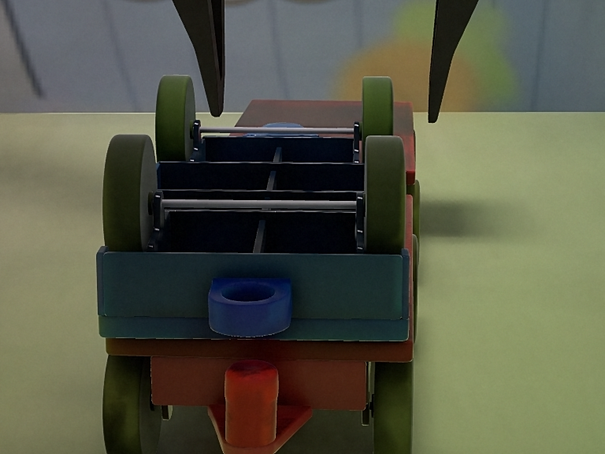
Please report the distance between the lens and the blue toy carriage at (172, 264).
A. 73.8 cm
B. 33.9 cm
B. 33.9 cm
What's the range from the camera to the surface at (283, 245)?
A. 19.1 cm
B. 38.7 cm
B. 38.7 cm
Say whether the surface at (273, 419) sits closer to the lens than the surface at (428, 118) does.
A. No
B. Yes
B. Yes
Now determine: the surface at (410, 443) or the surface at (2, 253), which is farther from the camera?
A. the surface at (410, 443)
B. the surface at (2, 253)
B. the surface at (2, 253)
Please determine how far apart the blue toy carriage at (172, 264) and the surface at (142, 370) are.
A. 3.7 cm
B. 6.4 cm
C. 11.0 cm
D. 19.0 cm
A. 3.7 cm
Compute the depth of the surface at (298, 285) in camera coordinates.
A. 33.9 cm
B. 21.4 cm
A. 33.9 cm
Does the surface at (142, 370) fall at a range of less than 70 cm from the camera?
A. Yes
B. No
A. Yes
